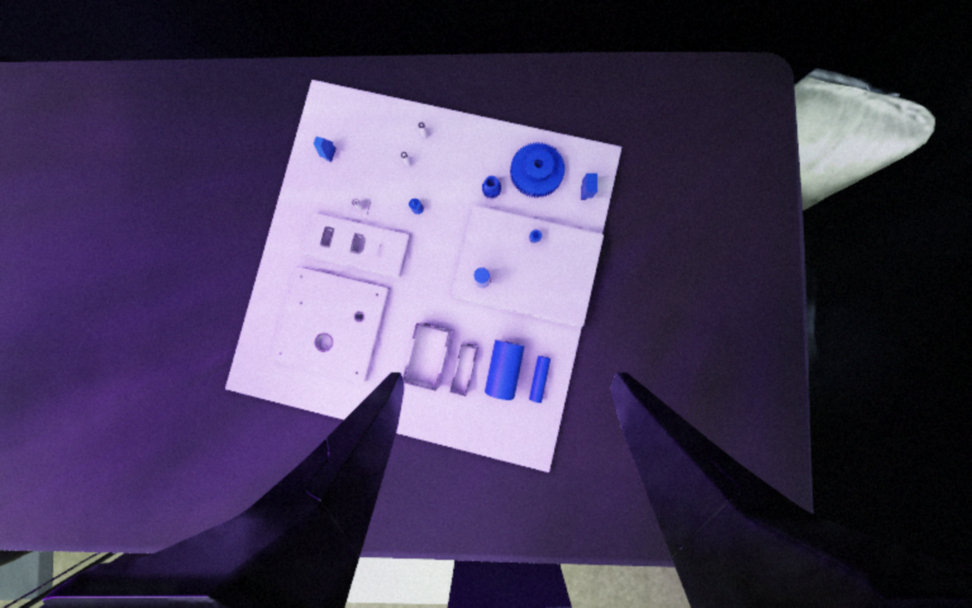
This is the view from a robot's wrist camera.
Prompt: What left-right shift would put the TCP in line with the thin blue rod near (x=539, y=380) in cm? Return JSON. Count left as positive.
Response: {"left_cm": -4.9}

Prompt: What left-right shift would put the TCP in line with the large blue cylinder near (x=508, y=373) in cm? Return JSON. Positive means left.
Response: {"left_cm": -1.4}

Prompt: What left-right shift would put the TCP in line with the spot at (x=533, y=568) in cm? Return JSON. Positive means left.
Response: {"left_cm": -5.2}

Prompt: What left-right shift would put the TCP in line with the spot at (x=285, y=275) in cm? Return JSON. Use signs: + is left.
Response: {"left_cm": 24.5}

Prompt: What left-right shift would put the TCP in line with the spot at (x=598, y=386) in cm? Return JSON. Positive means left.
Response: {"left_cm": -12.0}

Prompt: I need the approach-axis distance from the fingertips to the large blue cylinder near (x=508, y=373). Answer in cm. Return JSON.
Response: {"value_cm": 12.5}

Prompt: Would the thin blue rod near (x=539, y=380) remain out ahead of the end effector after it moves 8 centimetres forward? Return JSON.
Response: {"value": true}

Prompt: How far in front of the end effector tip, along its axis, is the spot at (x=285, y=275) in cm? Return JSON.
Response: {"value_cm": 21.9}

